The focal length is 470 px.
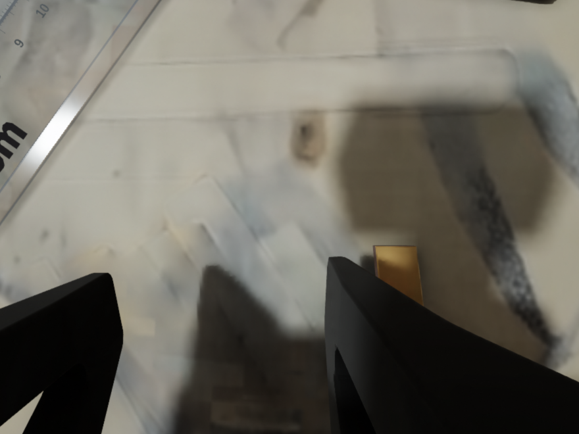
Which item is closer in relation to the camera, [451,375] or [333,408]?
[451,375]

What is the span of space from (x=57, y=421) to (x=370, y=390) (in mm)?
45

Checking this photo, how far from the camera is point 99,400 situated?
70mm

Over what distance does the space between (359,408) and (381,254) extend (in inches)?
2.23

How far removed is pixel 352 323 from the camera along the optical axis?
5.0 cm

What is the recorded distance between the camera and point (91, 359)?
0.068m

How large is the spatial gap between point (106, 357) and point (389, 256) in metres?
0.068

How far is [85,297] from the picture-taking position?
65 millimetres

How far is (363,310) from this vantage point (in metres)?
0.046

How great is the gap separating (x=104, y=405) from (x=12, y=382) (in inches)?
1.02

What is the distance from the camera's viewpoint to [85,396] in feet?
0.215

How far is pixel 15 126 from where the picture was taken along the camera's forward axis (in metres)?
0.117

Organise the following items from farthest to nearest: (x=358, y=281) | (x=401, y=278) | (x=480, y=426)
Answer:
(x=401, y=278) > (x=358, y=281) > (x=480, y=426)

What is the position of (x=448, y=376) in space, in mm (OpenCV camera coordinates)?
(10, 10, 31)

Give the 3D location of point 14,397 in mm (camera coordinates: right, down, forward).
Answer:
(-29, 19, 49)

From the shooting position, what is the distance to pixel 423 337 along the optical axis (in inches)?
1.50

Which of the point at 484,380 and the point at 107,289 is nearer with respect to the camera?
the point at 484,380

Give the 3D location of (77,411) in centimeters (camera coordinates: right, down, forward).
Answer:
(-2.9, 2.7, 6.4)

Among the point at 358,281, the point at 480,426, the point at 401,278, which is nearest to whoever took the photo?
the point at 480,426

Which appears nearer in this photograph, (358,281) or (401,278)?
(358,281)

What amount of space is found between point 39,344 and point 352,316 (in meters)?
0.036

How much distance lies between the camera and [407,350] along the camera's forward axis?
0.035 meters
